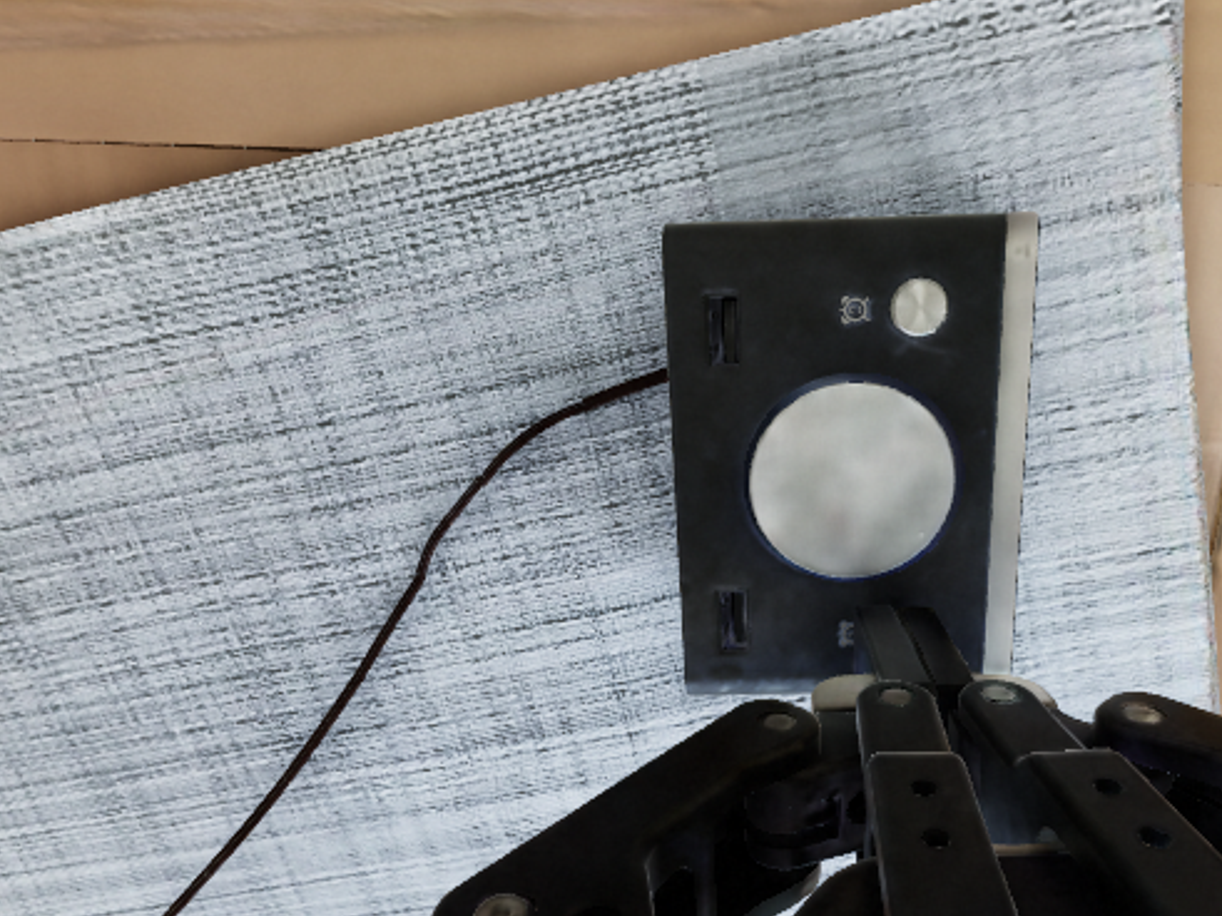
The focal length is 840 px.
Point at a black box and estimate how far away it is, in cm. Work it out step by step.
Pixel: (817, 411)
Endpoints: (672, 460), (1025, 449)
Size in pixels = sqrt((1025 - 672)^2 + (460 - 449)^2) = 353 px
Real size: about 6.8 cm
Depth = focal length * real size / size in pixels = 840 * 6.8 / 353 = 16.2 cm
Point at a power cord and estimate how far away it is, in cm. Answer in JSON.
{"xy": [175, 912], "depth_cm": 24.1}
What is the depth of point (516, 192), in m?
0.212
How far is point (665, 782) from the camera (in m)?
0.105
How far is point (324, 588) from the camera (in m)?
0.244
